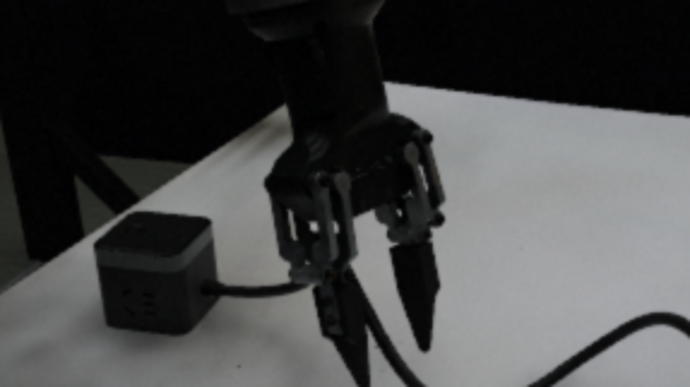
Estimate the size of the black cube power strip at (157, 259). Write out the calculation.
Real size ≈ 8.1 cm
Opposite edges: (157, 211), (157, 334)
Size in pixels = 334 − 211 = 123 px
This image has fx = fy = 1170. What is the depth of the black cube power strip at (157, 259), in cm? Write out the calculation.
Depth = focal length × real size ÷ size in pixels = 1170 × 8.1 ÷ 123 = 77.0 cm
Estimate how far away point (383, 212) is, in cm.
62.0
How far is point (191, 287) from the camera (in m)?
0.728
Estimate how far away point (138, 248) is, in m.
0.713
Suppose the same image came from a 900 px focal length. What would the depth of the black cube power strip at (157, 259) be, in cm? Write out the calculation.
Depth = focal length × real size ÷ size in pixels = 900 × 8.1 ÷ 123 = 59.3 cm
